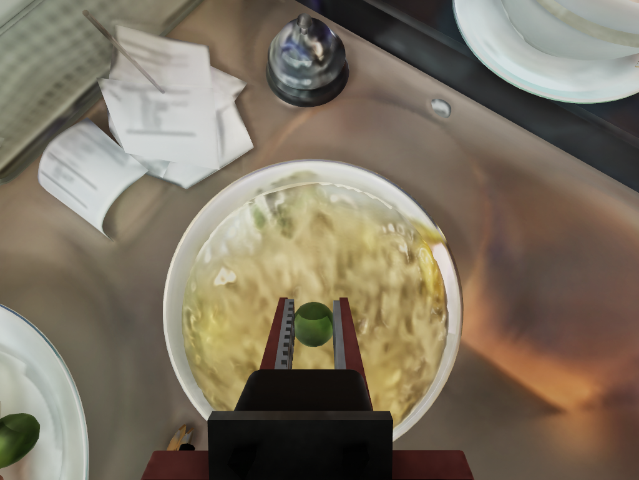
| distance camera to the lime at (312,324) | 0.135 m |
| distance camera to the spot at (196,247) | 0.230 m |
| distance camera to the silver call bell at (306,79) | 0.273 m |
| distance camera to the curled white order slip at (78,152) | 0.256 m |
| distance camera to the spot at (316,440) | 0.043 m |
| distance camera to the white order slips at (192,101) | 0.267 m |
